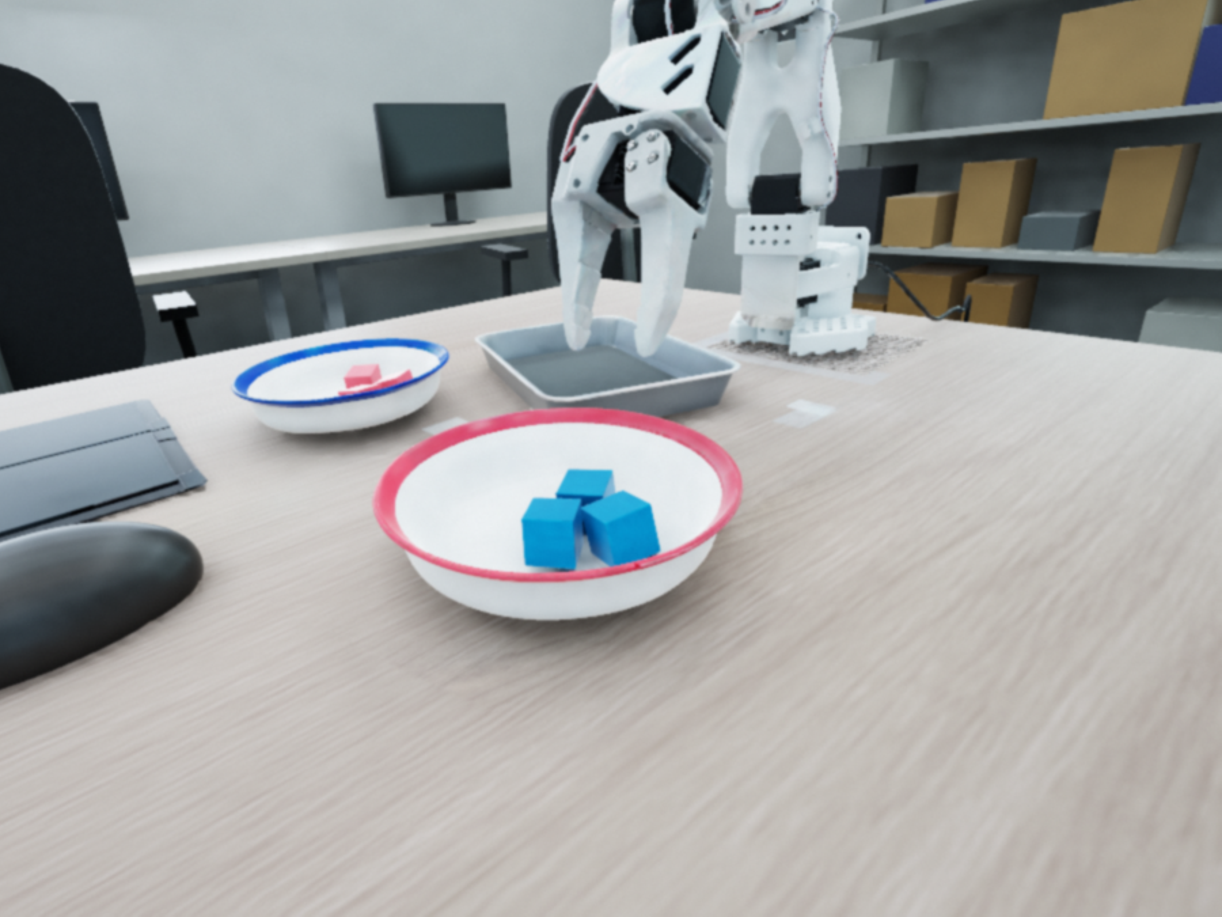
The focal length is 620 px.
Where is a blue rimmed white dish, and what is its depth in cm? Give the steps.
Location: (310, 404)
Opposite edges: (247, 400), (439, 372)
Span in pixels = sqrt((439 - 247)^2 + (400 - 372)^2) = 194 px
Real span: about 11.5 cm
Depth = focal length * real span / span in pixels = 620 * 11.5 / 194 = 36.8 cm
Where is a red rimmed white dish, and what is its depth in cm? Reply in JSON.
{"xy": [465, 501], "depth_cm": 28.2}
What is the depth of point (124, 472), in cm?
35.5
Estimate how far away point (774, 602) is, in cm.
21.8
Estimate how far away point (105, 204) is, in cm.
103.7
